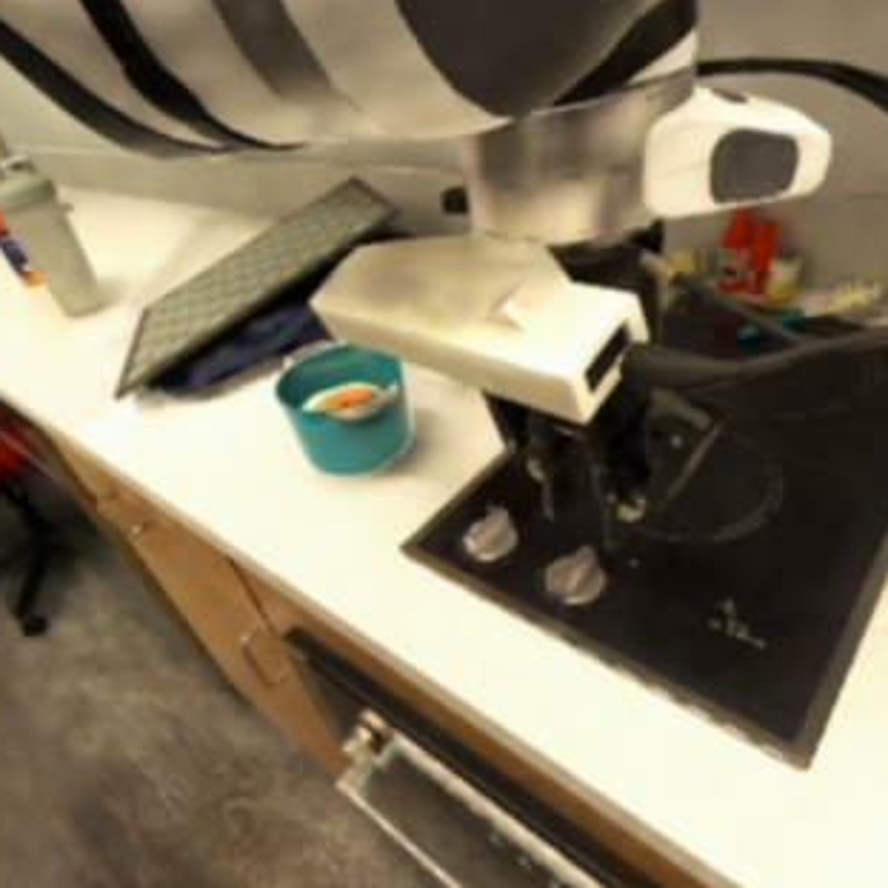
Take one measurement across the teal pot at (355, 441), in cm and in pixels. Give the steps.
Physical size ≈ 10.7 cm
Edge pixels: (286, 419), (407, 395)
Size in the image = √((407 − 286)² + (419 − 395)²) = 123 px
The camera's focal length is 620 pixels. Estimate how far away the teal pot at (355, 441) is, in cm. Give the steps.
Depth = focal length × physical size / size in the image = 620 × 10.7 / 123 = 53.9 cm
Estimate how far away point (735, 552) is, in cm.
43.1
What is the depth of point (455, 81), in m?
0.126
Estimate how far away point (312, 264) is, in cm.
74.8
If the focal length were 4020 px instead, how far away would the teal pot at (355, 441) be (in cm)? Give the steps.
Depth = focal length × physical size / size in the image = 4020 × 10.7 / 123 = 349.7 cm
